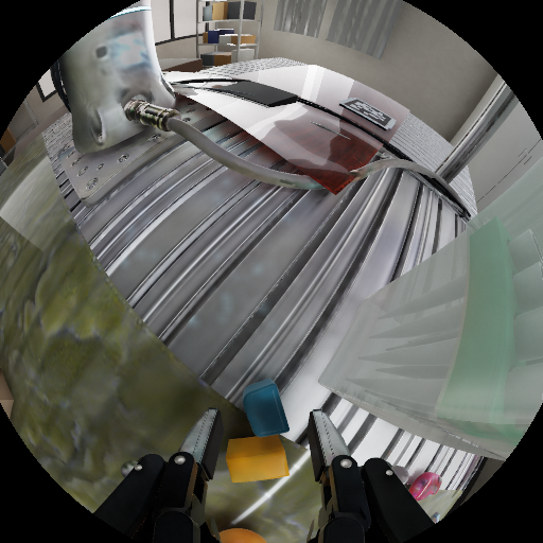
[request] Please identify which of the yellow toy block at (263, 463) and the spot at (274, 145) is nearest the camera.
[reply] The yellow toy block at (263, 463).
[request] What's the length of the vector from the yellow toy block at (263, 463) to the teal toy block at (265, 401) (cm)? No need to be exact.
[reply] 4 centimeters.
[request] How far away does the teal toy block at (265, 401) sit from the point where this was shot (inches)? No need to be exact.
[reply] 4 inches.
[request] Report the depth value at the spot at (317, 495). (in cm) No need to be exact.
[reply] 9 centimeters.
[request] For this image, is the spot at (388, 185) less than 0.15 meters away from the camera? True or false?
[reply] False.
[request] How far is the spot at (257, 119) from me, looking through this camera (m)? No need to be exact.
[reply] 0.20 meters.
